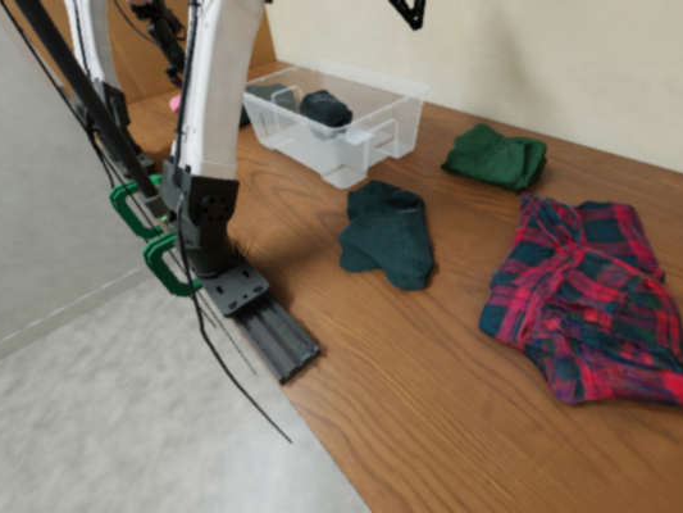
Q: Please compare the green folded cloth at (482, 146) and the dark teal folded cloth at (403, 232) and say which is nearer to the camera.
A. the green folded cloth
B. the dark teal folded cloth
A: B
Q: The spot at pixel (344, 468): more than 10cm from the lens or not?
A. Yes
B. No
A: A
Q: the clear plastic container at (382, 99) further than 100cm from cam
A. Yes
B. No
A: B
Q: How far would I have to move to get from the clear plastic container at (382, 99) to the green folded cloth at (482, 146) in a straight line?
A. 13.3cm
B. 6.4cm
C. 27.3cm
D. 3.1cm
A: C
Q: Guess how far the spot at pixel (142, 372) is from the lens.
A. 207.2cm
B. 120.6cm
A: B
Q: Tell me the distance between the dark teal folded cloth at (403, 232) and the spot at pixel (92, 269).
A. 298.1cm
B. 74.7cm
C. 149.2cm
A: C
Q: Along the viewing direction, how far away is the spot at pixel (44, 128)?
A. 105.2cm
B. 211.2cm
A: A
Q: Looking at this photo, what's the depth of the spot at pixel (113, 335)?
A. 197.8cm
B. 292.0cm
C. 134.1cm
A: C
